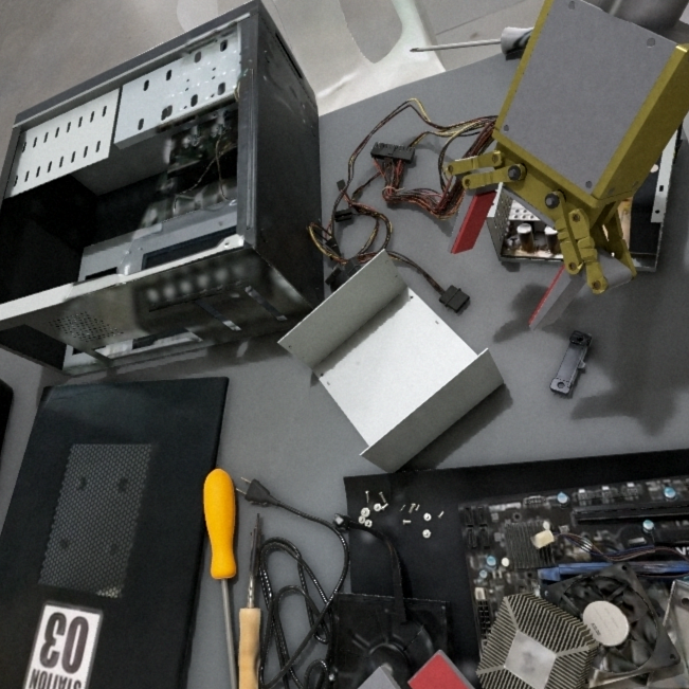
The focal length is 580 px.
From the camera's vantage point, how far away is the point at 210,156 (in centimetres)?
76.7

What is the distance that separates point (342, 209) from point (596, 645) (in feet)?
1.67

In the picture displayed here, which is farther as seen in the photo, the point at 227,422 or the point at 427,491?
the point at 227,422

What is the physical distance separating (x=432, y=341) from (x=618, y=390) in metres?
0.17

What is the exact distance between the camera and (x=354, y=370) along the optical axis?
0.64 meters

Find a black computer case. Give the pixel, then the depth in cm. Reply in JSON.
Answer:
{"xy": [95, 300], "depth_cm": 60.2}

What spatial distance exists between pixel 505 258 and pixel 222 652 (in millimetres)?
486

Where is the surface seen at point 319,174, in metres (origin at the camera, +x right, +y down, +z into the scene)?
(-0.035, -0.223, 0.755)

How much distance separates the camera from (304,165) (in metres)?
0.71

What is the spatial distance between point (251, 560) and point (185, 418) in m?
0.19

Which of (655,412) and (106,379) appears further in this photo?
(106,379)

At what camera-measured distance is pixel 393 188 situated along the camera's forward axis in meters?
0.69

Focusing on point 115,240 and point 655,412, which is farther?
point 115,240

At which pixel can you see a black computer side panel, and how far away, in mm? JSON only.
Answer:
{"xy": [83, 564], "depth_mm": 659}

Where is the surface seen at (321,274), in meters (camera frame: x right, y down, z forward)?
(-0.029, -0.084, 0.690)

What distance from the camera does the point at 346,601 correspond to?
0.53 metres

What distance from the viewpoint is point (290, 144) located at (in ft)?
2.21

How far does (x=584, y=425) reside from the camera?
1.762 feet

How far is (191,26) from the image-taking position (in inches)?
42.10
